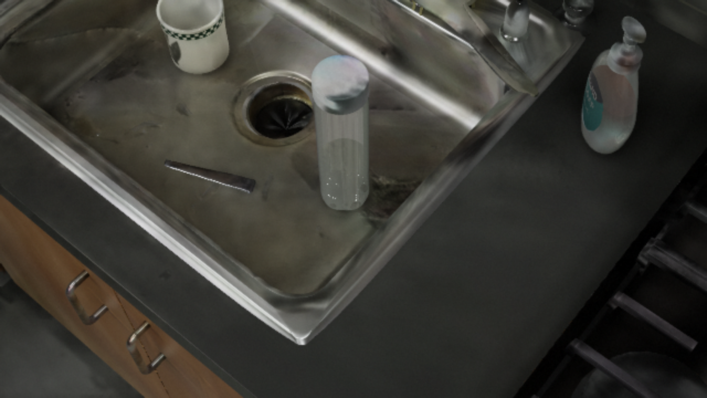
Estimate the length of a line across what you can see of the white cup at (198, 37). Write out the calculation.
True size: about 7.8 cm
Opposite edges: (165, 37), (227, 37)
Size in the image = 227 - 165 = 62 px
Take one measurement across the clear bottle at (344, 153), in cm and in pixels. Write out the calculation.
True size: about 5.5 cm
Opposite edges: (317, 153), (368, 153)
Size in the image = 368 - 317 = 51 px
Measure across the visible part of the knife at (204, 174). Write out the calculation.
True size: about 11.4 cm
Opposite edges: (164, 164), (255, 187)
Size in the image = sqrt((255 - 164)^2 + (187 - 164)^2) = 94 px
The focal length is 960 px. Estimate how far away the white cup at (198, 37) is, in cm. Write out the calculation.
Distance = focal length * true size / size in the image = 960 * 7.8 / 62 = 120.8 cm
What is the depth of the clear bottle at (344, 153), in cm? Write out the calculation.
Distance = focal length * true size / size in the image = 960 * 5.5 / 51 = 103.5 cm
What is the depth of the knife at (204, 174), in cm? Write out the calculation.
Distance = focal length * true size / size in the image = 960 * 11.4 / 94 = 116.4 cm
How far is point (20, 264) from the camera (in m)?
1.532
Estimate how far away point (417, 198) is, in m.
0.967
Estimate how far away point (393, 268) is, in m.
0.932
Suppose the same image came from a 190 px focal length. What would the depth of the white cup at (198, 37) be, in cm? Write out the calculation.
Distance = focal length * true size / size in the image = 190 * 7.8 / 62 = 23.9 cm
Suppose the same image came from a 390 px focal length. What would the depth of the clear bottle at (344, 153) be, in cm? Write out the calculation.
Distance = focal length * true size / size in the image = 390 * 5.5 / 51 = 42.1 cm
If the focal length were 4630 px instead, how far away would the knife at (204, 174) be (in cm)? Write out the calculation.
Distance = focal length * true size / size in the image = 4630 * 11.4 / 94 = 561.5 cm
